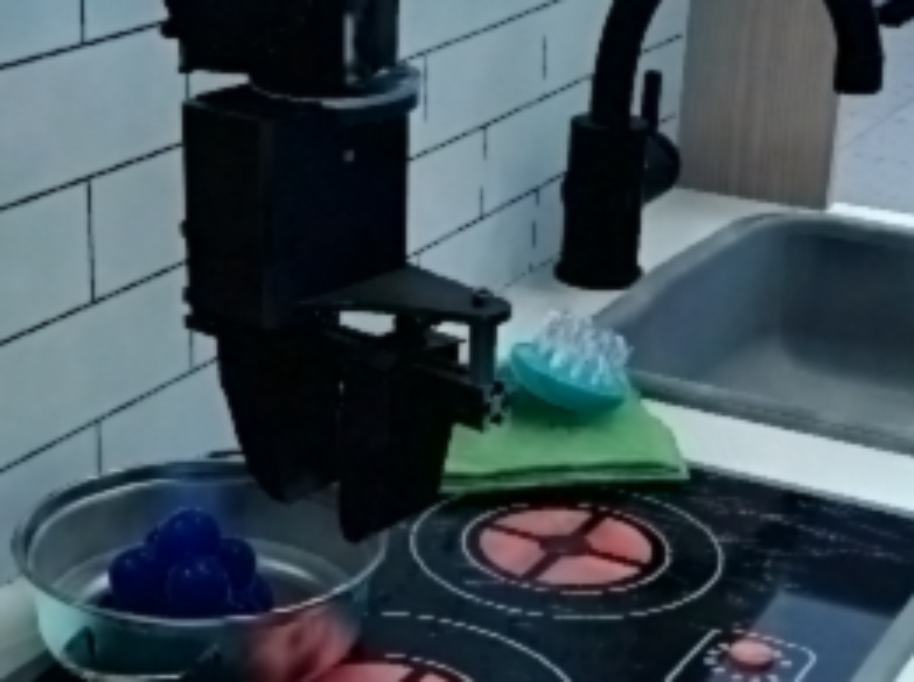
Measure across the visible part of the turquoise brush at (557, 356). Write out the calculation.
Physical size ≈ 3.7 cm
Edge pixels: (515, 342), (615, 376)
Size in the image = √((615 − 515)² + (376 − 342)²) = 106 px
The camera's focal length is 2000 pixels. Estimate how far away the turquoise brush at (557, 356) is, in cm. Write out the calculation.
Depth = focal length × physical size / size in the image = 2000 × 3.7 / 106 = 69.8 cm
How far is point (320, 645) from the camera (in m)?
0.51
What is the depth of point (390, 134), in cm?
45.0
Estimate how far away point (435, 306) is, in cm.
44.3
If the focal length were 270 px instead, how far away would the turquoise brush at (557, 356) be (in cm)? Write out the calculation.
Depth = focal length × physical size / size in the image = 270 × 3.7 / 106 = 9.4 cm
